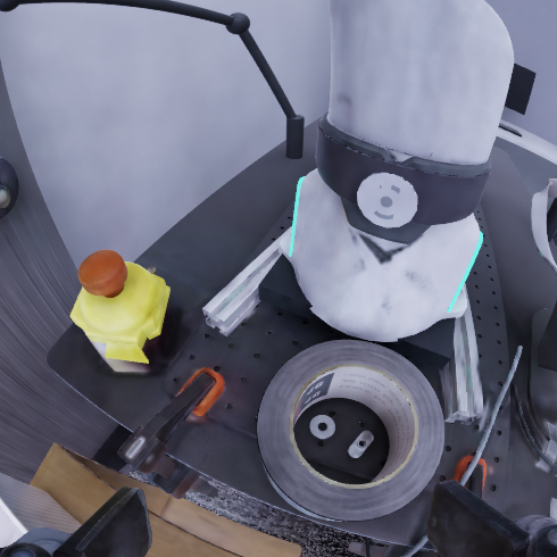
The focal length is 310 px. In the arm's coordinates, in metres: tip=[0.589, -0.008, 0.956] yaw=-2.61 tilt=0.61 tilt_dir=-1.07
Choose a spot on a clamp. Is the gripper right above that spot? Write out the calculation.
Clamp: pixel (140, 456)
Where the gripper would land: (272, 515)
Gap right in the picture ≈ -0.092 m
Gap up in the picture ≈ 0.027 m
Picture right, in the arm's axes = (cos(yaw), sin(yaw)) = (cos(-2.61), sin(-2.61)) = (-0.862, -0.507)
Picture up, in the arm's axes = (-sin(yaw), cos(yaw)) = (0.507, -0.862)
Move = gap right × picture right + gap up × picture up = -0.092 × (-0.862, -0.507) + 0.027 × (0.507, -0.862) = (0.093, 0.023) m
Goal = tip + move = (0.589, -0.008) + (0.093, 0.023) = (0.682, 0.015) m
Distance to move = √(0.093² + 0.023²) = 0.096 m
Lined up (within 0.02 m)? 0.096 ≥ 0.02, so no
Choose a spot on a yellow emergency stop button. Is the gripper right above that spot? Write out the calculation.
Yellow emergency stop button: pixel (124, 324)
Where the gripper would land: (272, 515)
Gap right in the picture ≈ -0.120 m
Gap up in the picture ≈ 0.122 m
Picture right, in the arm's axes = (cos(yaw), sin(yaw)) = (cos(-2.61), sin(-2.61)) = (-0.862, -0.507)
Picture up, in the arm's axes = (-sin(yaw), cos(yaw)) = (0.507, -0.862)
Move = gap right × picture right + gap up × picture up = -0.120 × (-0.862, -0.507) + 0.122 × (0.507, -0.862) = (0.165, -0.044) m
Goal = tip + move = (0.589, -0.008) + (0.165, -0.044) = (0.754, -0.052) m
Distance to move = √(0.165² + (-0.044)²) = 0.171 m
Lined up (within 0.02 m)? 0.171 ≥ 0.02, so no
